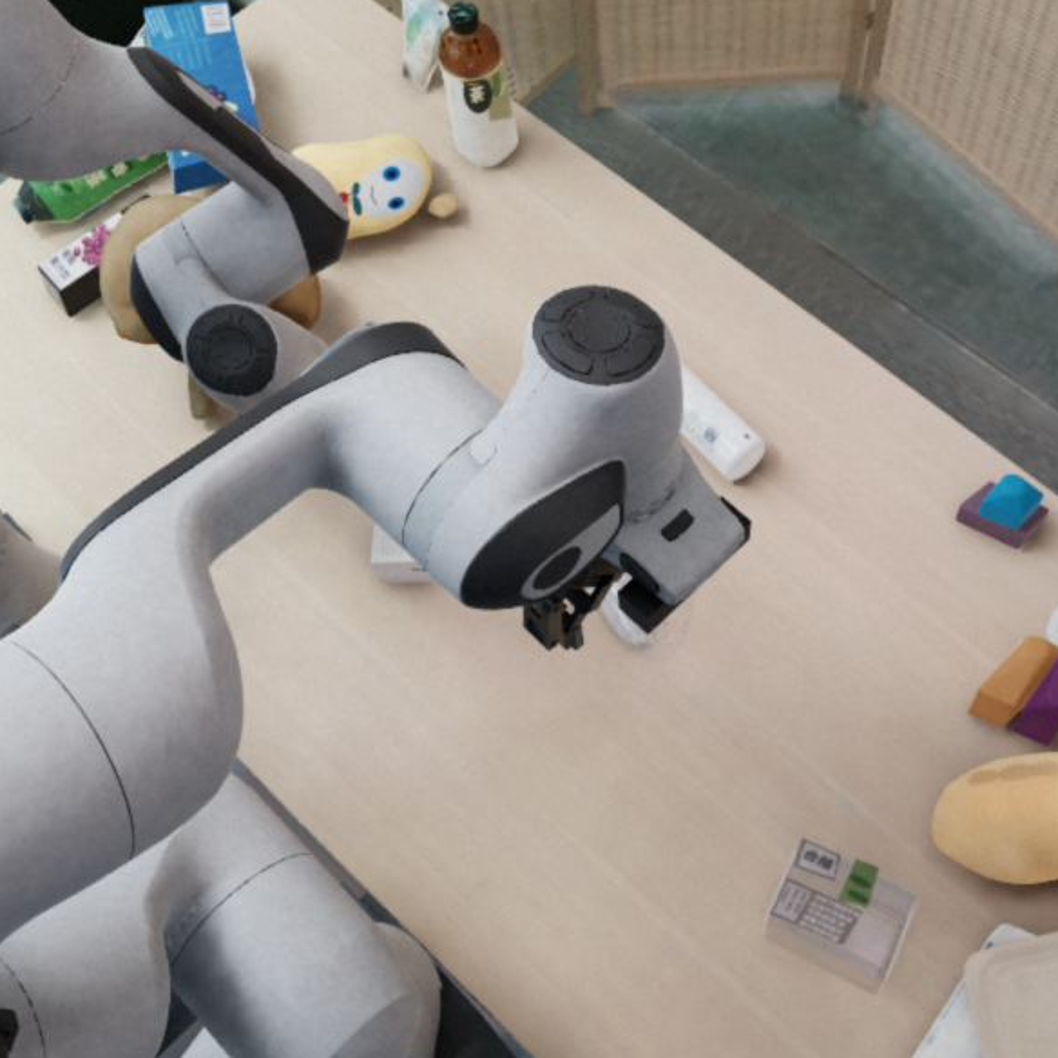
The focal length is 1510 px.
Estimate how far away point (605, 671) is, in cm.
136.1
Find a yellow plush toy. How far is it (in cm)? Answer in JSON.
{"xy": [1024, 807], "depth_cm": 121.2}
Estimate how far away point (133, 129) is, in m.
1.048
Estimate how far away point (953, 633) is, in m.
1.365
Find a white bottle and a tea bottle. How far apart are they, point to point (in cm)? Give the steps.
White bottle: pixel (709, 433), depth ~ 142.3 cm
Tea bottle: pixel (475, 122), depth ~ 157.7 cm
Gap across the image ~ 40.4 cm
Depth gap = 157.7 - 142.3 = 15.4 cm
Distance = sqrt(gap across the image**2 + depth gap**2) = sqrt(40.4**2 + 15.4**2) = 43.2 cm
